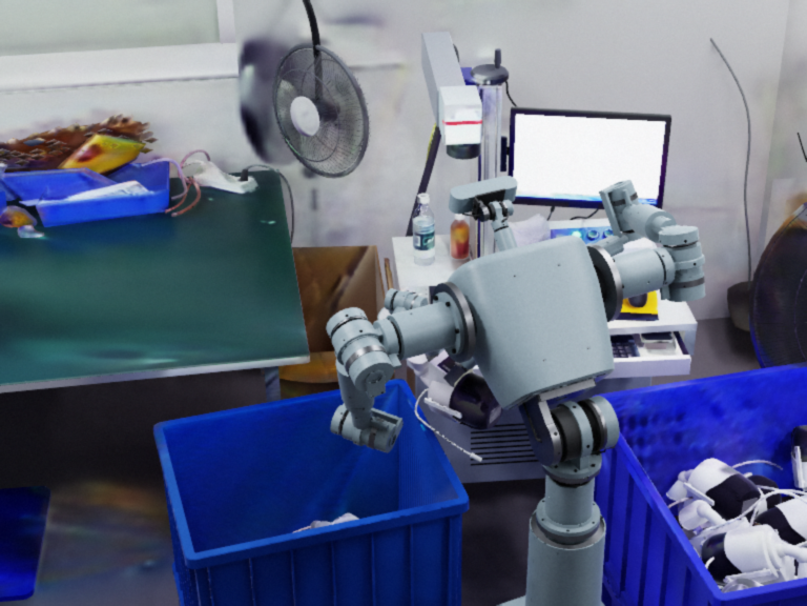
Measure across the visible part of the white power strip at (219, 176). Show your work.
True span: about 21.6 cm
Endpoints: (195, 171), (258, 186)
Span in the image = sqrt((258 - 195)^2 + (186 - 171)^2) = 65 px
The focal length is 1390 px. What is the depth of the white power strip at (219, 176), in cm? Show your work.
Depth = focal length * true span / span in the image = 1390 * 21.6 / 65 = 461.9 cm
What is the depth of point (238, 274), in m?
4.06
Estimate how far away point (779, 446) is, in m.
3.86
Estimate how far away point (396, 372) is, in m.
4.98
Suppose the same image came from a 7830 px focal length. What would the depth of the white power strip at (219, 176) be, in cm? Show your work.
Depth = focal length * true span / span in the image = 7830 * 21.6 / 65 = 2602.0 cm
